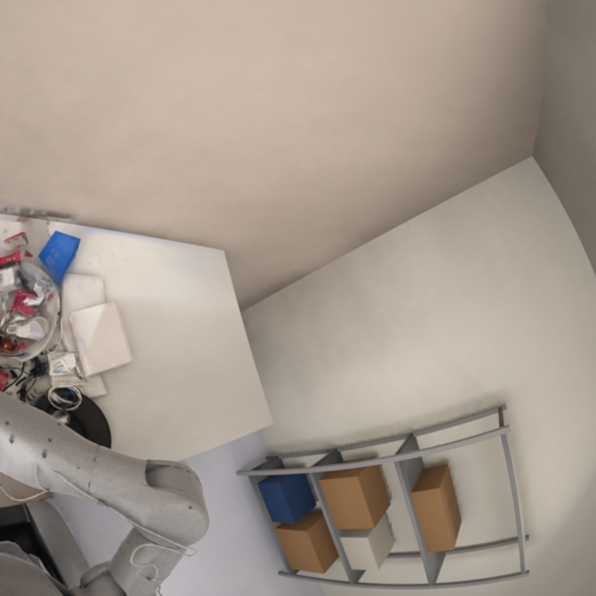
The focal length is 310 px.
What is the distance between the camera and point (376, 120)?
853mm

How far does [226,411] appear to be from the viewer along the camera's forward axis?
1045mm

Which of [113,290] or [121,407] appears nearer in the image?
[121,407]

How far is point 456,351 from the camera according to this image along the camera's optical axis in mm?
1555

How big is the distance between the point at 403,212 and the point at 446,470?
1485 millimetres

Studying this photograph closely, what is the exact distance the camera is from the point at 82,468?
27.3 centimetres

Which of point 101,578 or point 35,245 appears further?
point 35,245

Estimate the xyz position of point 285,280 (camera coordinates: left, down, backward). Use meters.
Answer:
(0.086, -0.118, -2.111)

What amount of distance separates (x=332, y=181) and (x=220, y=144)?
1.661 feet

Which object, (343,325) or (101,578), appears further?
(343,325)

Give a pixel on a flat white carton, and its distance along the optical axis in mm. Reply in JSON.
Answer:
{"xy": [70, 378], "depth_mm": 633}

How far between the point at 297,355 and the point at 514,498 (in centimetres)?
166.9

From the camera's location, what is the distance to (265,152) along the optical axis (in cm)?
87.2

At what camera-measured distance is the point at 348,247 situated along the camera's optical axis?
1.869 m

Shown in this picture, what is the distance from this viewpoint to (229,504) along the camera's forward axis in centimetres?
180.0

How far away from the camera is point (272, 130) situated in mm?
787

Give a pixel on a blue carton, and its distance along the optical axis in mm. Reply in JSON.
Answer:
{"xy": [62, 249], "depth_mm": 684}

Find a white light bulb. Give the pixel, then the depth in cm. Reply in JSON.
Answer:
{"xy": [34, 329], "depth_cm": 56.4}

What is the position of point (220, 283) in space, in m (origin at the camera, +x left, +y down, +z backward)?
(0.336, -0.064, -1.297)

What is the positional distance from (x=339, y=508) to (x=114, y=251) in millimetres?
1791

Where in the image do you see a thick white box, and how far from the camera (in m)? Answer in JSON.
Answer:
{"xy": [101, 354], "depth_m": 0.698}
